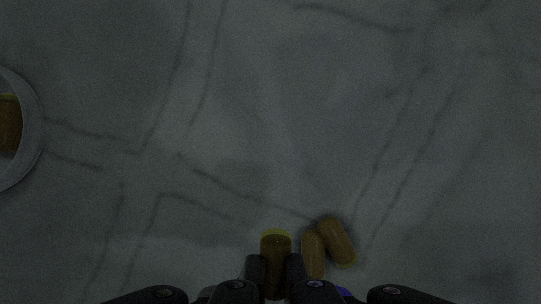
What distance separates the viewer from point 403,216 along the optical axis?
0.177 meters

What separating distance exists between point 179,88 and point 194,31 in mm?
30

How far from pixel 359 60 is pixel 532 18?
0.317 ft

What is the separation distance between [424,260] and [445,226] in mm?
21

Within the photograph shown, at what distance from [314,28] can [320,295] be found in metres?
0.119

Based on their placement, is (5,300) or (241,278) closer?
(241,278)

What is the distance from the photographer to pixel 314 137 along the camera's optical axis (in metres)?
0.168

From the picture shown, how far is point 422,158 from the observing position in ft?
0.555

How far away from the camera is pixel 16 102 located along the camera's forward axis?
0.521 ft

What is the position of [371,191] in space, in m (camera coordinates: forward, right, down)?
(0.178, 0.053, 0.021)

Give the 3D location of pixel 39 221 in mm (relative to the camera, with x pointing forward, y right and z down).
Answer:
(173, -117, 35)

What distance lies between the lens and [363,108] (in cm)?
16.6

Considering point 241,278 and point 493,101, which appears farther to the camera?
point 493,101

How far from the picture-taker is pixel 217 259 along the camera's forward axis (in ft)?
0.599

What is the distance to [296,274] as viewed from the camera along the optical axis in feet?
0.350

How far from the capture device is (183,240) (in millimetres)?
180
